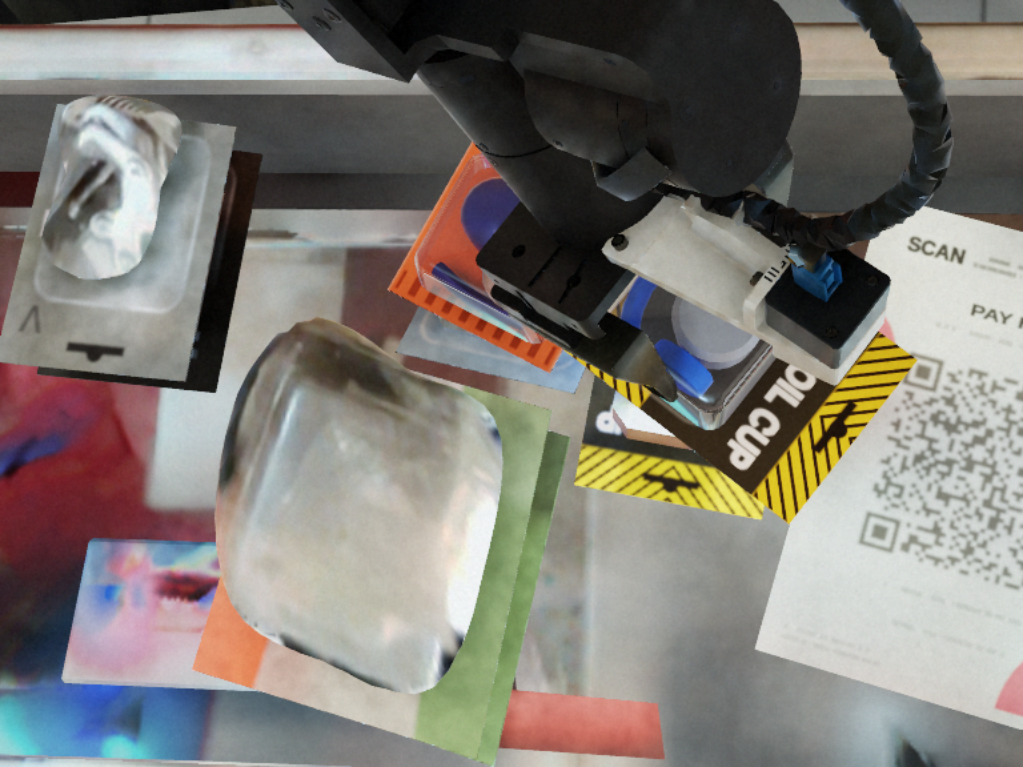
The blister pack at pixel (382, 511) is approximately 0.13 metres in width.
